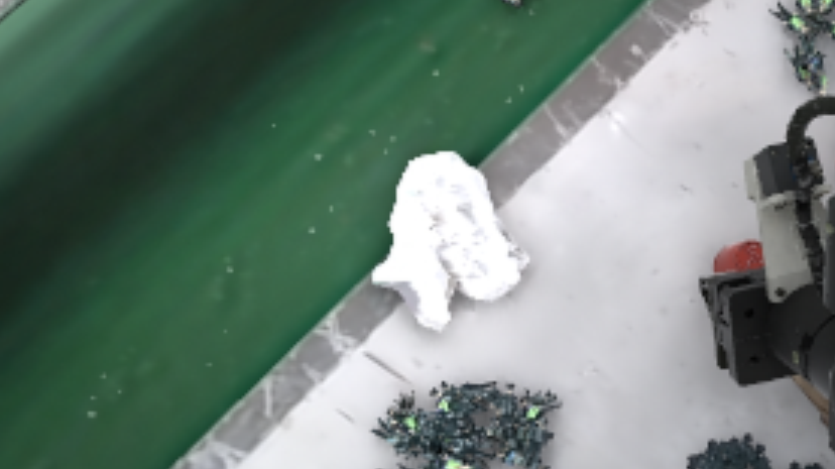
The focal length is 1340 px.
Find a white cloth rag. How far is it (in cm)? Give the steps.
Location: (437, 249)
Edge pixels: (375, 275), (492, 207)
Size in pixels = √((492 − 375)² + (275 − 207)²) = 135 px
Actual size ≈ 9.6 cm
Depth = focal length × actual size / size in pixels = 1340 × 9.6 / 135 = 95.3 cm
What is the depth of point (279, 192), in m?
0.96
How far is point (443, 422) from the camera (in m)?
0.90
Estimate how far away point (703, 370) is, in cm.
91.8
